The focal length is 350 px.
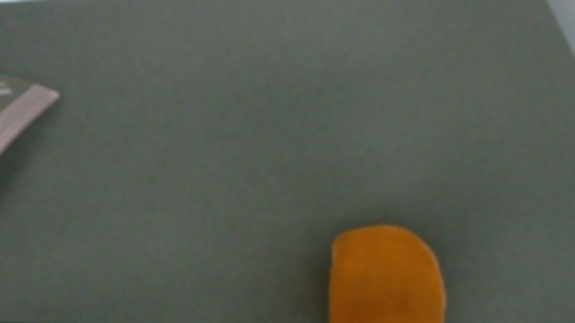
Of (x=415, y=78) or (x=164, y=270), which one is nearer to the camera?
(x=164, y=270)

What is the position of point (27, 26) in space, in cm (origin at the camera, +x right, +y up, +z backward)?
(-15.6, 8.4, -28.8)

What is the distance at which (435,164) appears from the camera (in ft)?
0.848

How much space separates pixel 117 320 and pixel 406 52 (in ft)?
0.921

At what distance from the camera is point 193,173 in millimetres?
253

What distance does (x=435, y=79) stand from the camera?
28.7cm

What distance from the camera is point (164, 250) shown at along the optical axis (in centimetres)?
23.4

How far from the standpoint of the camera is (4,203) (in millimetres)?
245

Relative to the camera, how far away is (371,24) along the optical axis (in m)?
0.304

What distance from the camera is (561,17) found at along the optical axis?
1.036ft

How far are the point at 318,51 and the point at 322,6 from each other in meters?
0.044

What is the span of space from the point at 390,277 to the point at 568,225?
0.666ft

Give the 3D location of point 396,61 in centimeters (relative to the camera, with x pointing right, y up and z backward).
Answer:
(9.7, 8.4, -29.2)

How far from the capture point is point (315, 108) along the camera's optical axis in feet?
0.896

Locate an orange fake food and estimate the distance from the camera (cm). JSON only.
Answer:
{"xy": [380, 277], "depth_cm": 16.0}

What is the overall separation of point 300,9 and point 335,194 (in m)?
0.158
